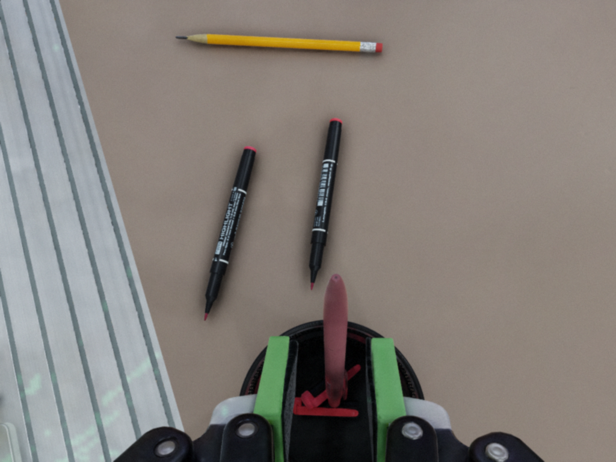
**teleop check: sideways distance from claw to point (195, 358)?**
Just about 87 mm left.

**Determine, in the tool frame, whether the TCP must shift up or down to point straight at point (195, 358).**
To aim directly at point (195, 358), the end effector must shift, in its own frame, down.

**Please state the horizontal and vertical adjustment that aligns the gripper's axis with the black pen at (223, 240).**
It's 73 mm left and 26 mm down in the gripper's frame.

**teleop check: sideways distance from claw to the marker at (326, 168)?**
Just about 5 mm left.

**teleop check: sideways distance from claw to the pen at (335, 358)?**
Just about 2 mm right.

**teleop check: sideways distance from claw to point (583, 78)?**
Just about 183 mm right.

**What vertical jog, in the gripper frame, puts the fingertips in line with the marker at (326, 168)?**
You'd move 15 mm up.

